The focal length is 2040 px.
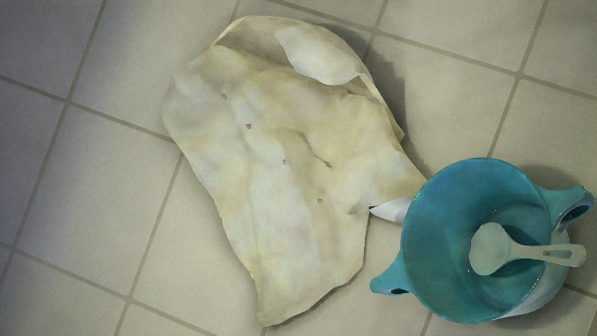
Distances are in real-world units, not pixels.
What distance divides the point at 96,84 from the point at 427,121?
26.9 centimetres

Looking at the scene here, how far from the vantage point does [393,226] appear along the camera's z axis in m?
1.28

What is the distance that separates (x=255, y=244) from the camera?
52.01 inches

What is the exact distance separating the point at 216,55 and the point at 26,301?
0.23 metres

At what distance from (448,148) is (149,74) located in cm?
24.4

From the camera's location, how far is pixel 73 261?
1.41 m

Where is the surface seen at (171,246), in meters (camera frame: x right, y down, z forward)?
(-0.085, 0.053, 1.371)

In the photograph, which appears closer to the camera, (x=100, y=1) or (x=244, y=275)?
(x=244, y=275)

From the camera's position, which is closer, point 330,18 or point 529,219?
point 529,219

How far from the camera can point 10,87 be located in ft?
4.84

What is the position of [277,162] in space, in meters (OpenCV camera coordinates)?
(-0.013, -0.003, 1.304)

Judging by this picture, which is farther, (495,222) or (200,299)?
(200,299)

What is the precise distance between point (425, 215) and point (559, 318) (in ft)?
0.33

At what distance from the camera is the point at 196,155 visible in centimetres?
135.0

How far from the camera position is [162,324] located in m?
1.36

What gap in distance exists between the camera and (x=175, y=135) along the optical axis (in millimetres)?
1360

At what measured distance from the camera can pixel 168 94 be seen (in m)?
1.35
